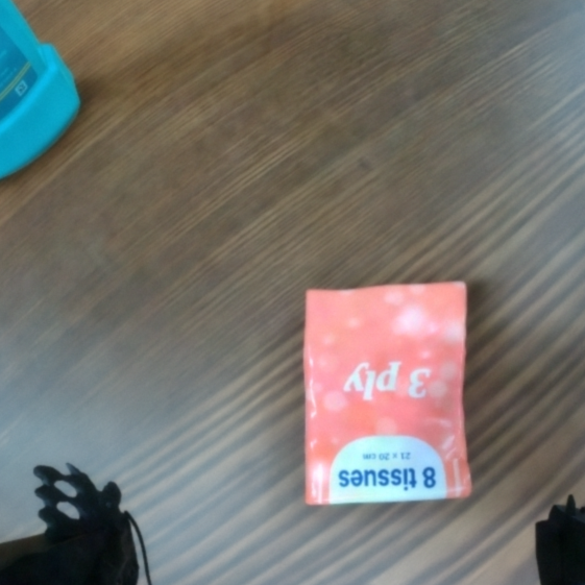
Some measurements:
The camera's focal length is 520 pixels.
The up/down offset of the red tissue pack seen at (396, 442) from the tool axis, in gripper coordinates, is 14 mm down.
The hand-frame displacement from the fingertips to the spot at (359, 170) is 9 mm right, 78 mm up and 139 mm forward.
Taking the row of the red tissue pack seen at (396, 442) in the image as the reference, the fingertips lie below it.
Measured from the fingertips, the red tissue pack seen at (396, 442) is 82 mm away.
